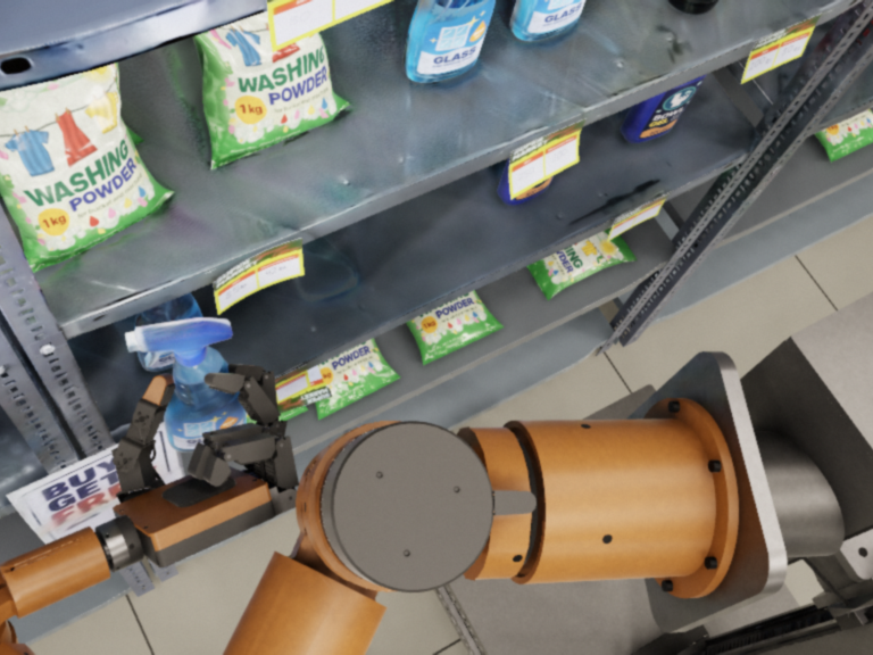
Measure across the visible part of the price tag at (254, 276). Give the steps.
Actual size ~ 10.2 cm
Endpoints: (215, 295), (302, 254)
Size in the image = sqrt((302 - 215)**2 + (295 - 254)**2) = 96 px
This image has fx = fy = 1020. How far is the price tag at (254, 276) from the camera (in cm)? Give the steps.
Distance from the camera = focal length * actual size / size in the image = 1020 * 10.2 / 96 = 108.4 cm
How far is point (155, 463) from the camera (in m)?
1.411
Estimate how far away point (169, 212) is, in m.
1.033
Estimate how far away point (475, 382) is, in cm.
225.5
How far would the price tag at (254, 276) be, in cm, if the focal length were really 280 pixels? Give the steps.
Distance from the camera = focal length * actual size / size in the image = 280 * 10.2 / 96 = 29.8 cm
